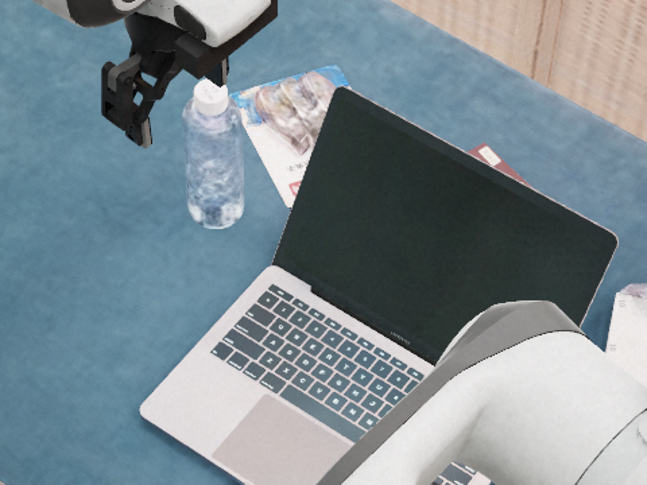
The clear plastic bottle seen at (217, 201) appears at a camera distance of 1.7 metres.
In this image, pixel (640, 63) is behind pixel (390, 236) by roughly 0.8 metres.
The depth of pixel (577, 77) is 2.6 metres.
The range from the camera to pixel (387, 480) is 0.9 metres.
